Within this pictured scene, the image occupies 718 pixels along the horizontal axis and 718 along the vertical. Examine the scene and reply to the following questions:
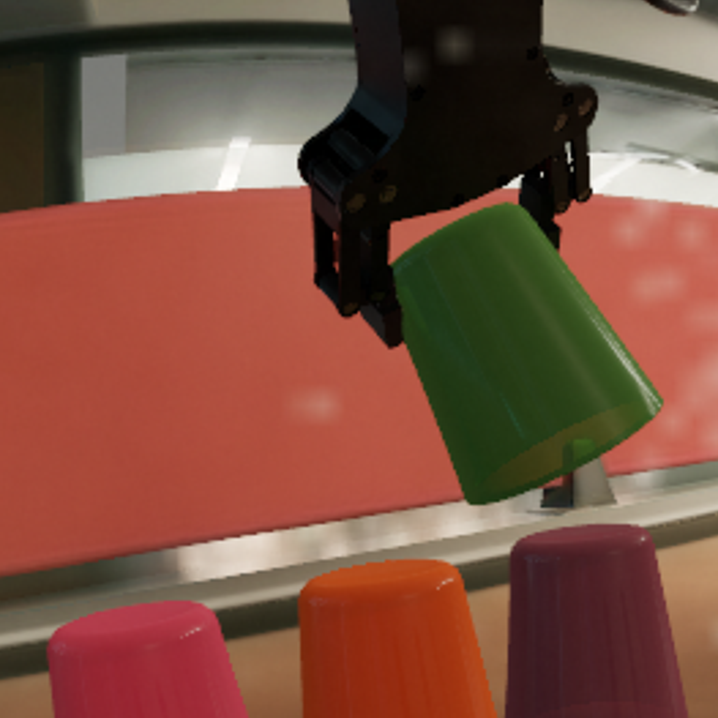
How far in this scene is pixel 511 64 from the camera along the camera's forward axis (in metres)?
0.191

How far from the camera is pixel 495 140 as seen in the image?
0.683 feet

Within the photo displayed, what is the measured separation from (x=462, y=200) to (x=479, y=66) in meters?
0.045

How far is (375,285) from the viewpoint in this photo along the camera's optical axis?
231 millimetres

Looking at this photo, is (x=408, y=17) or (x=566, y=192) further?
(x=566, y=192)

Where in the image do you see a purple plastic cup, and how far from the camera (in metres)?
(585, 708), 0.235 metres

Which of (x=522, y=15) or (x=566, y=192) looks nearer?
(x=522, y=15)

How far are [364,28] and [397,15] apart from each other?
21mm

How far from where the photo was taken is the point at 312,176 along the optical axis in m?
0.209

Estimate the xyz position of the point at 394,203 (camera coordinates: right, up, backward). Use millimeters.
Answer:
(9, 44, -206)

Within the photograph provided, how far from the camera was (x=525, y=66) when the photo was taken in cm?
19.4

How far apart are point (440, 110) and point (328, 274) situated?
0.225 feet

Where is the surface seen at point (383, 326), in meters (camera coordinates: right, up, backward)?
(0.008, 0.011, -0.247)

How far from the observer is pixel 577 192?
0.250 m

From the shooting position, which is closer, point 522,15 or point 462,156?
point 522,15

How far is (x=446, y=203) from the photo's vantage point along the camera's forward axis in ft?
0.710

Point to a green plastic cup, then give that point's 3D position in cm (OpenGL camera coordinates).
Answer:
(561, 361), at (6.1, 0.0, -22.2)

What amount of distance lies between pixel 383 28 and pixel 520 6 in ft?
0.119

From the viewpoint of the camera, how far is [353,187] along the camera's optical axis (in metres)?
0.194
